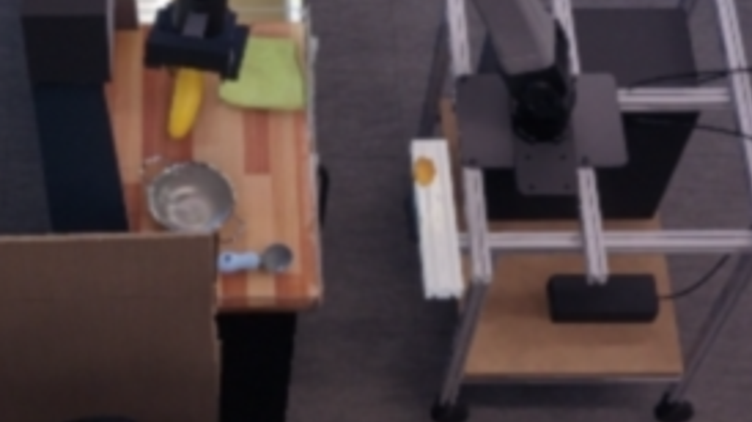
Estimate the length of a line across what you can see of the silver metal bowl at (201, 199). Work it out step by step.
Real size ≈ 10.0 cm
Endpoints: (146, 187), (233, 207)
Size in the image = √((233 - 146)² + (207 - 187)²) = 89 px
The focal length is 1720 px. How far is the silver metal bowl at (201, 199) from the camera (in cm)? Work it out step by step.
Distance = focal length × real size / size in the image = 1720 × 10.0 / 89 = 193.3 cm
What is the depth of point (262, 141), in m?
1.985
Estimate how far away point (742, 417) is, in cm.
238.1
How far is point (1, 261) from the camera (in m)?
1.683
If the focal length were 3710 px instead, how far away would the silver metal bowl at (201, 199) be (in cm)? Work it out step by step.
Distance = focal length × real size / size in the image = 3710 × 10.0 / 89 = 416.9 cm
